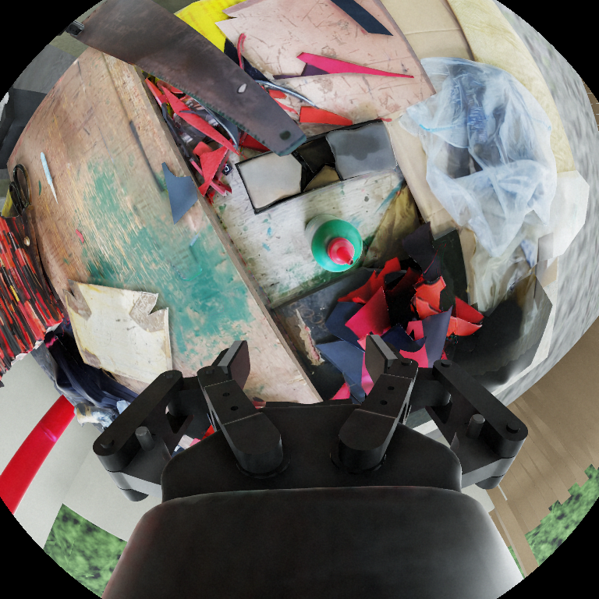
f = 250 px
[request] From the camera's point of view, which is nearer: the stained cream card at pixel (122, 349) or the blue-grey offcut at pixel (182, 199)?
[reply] blue-grey offcut
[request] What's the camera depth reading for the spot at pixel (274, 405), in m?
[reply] 0.082
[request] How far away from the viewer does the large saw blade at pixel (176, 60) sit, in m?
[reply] 0.146
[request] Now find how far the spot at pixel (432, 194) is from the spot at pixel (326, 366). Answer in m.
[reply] 0.303
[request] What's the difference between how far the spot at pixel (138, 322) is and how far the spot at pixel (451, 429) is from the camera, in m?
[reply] 0.230
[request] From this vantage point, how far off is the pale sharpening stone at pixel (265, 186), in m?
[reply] 0.257
